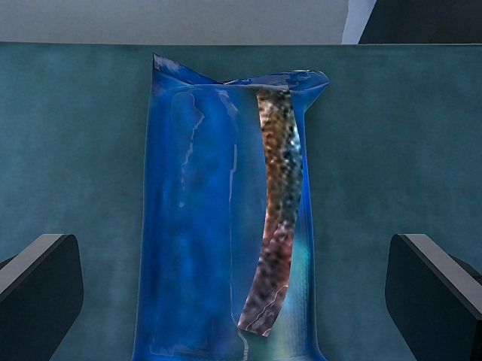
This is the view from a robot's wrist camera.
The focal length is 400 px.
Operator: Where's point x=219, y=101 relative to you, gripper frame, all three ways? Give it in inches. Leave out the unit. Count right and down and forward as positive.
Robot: [-0.2, -1.6, +0.8]
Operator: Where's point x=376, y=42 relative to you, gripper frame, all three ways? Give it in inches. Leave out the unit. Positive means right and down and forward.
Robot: [+5.8, -2.8, +14.1]
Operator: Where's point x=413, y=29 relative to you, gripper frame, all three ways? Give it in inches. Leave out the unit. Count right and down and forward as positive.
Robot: [+5.6, -3.0, +10.0]
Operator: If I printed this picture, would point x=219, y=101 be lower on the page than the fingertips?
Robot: no
